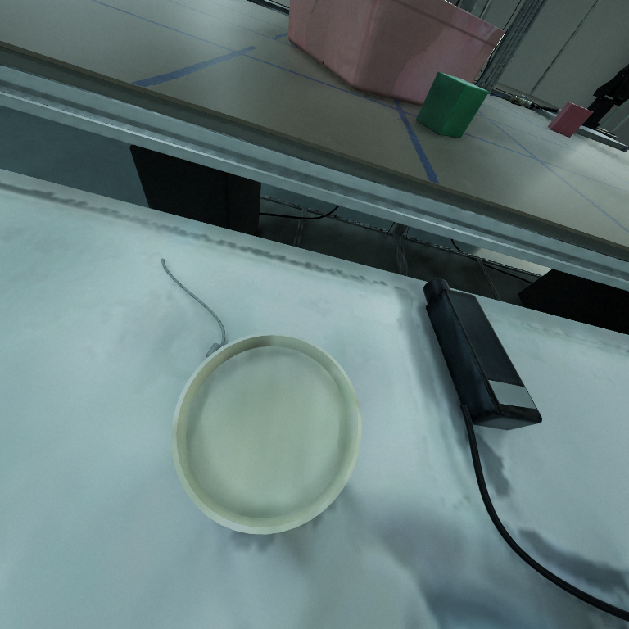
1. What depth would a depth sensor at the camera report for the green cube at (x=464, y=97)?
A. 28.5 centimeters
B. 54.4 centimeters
A. 28.5 centimeters
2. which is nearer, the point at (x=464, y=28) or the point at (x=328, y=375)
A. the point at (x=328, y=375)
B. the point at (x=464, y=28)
A. the point at (x=328, y=375)
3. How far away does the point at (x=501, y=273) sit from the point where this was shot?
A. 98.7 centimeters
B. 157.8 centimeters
B. 157.8 centimeters
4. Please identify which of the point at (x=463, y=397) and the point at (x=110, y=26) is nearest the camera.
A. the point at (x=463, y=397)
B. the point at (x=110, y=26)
A. the point at (x=463, y=397)
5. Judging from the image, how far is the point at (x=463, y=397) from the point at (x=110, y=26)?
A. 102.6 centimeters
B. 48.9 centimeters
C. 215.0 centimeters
B. 48.9 centimeters
